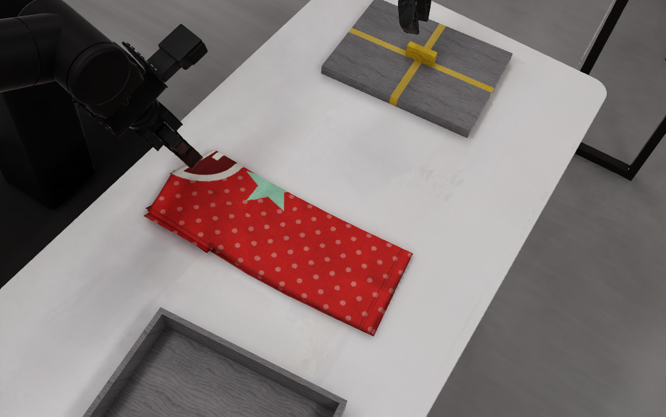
camera distance: the surface at (16, 116) less than the surface at (114, 385)? Return a boolean. -> false
What is the true 3D distance from the lid at (436, 80) to the surface at (16, 116)? -> 0.83 meters
What distance separates the lid at (436, 80) from the camera? -> 1.30 meters
What's the camera depth reading for the surface at (399, 171)? -> 1.20 meters
Does the surface at (203, 2) appear deeper in the image than the surface at (101, 158)? Return a boolean. -> true
Which is at less depth: the surface at (138, 12) or the surface at (377, 225)? -> the surface at (377, 225)
What's the spatial distance between the surface at (138, 12) and the surface at (101, 158)? -> 0.89 meters
